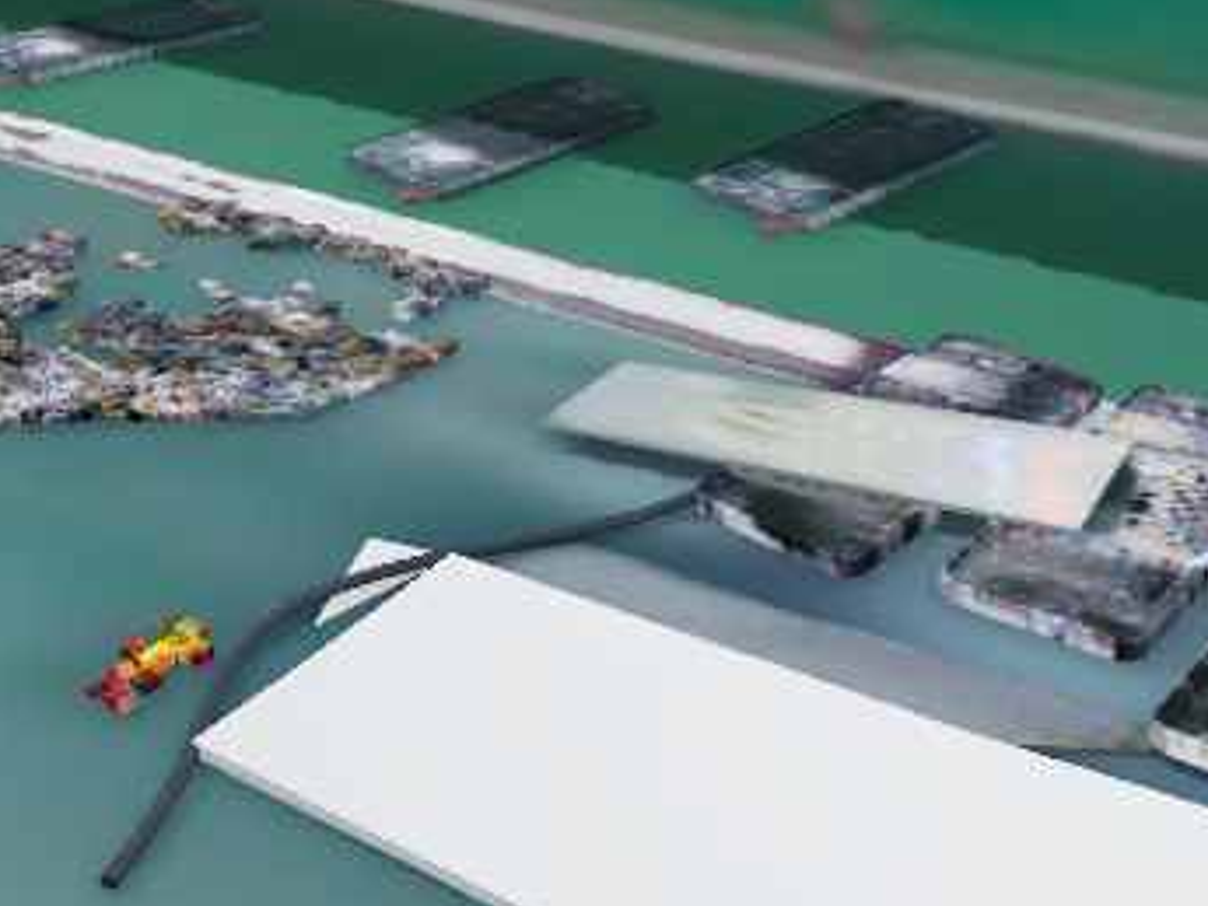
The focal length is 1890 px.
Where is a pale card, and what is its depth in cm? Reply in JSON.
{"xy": [971, 470], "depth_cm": 73.0}
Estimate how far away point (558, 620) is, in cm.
66.2
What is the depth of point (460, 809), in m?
0.583
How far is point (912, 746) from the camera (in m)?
0.602
